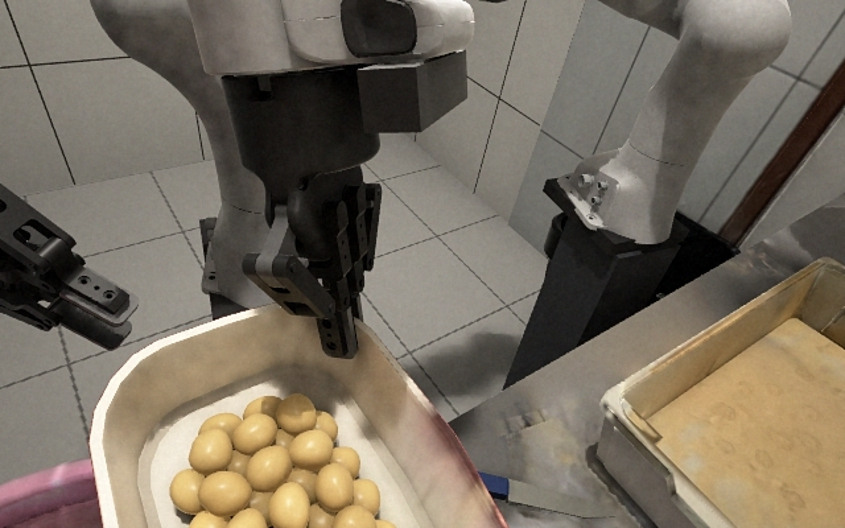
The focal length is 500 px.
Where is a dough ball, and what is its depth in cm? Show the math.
Pixel: (231, 486)
Opposite edges: (198, 435), (234, 514)
Apparent size = sqrt((234 - 198)^2 + (514 - 435)^2) = 87 px
Actual size ≈ 4.6 cm
Depth = focal length * actual size / apparent size = 500 * 4.6 / 87 = 26.4 cm
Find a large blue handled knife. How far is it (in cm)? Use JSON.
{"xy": [527, 495], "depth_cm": 49.0}
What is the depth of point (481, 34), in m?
1.920
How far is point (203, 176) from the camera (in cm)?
204.6
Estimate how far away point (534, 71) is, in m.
1.770
